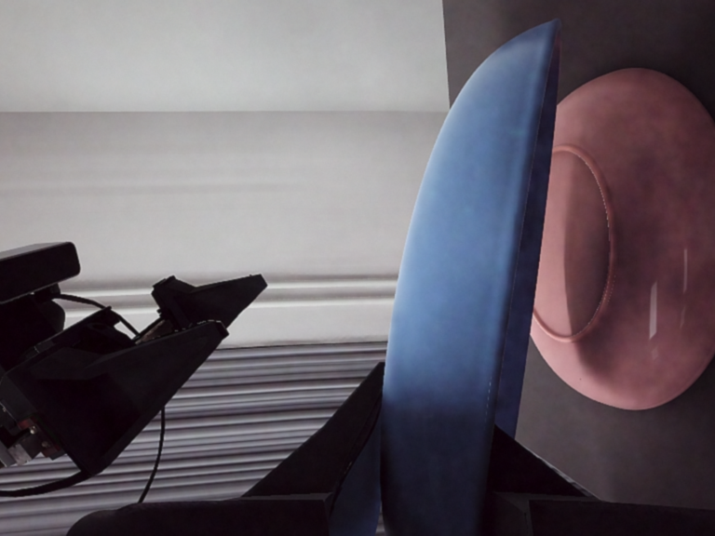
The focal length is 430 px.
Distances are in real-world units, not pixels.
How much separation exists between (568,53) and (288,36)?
0.816m

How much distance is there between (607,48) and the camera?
9.33 inches

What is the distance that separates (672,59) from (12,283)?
363 millimetres

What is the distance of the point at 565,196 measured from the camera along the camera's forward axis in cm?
24.0

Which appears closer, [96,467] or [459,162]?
[459,162]

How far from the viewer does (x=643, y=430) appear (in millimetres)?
219

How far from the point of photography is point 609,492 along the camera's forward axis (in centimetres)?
25.3

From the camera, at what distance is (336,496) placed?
69mm

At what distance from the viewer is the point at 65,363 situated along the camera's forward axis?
21.1 cm

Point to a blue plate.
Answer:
(486, 175)

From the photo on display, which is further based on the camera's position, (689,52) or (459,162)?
(689,52)

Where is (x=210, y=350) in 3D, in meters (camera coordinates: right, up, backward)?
(-0.073, -0.042, -0.224)

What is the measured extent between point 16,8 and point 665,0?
1.110m

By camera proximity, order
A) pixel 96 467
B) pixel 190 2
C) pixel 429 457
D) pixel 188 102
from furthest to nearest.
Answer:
pixel 188 102, pixel 190 2, pixel 96 467, pixel 429 457

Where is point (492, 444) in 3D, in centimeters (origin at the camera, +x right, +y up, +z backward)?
(2.6, -3.3, -7.9)

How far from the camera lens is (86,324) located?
275mm

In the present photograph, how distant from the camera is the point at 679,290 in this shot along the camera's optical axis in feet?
0.547

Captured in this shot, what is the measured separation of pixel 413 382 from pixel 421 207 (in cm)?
3.5
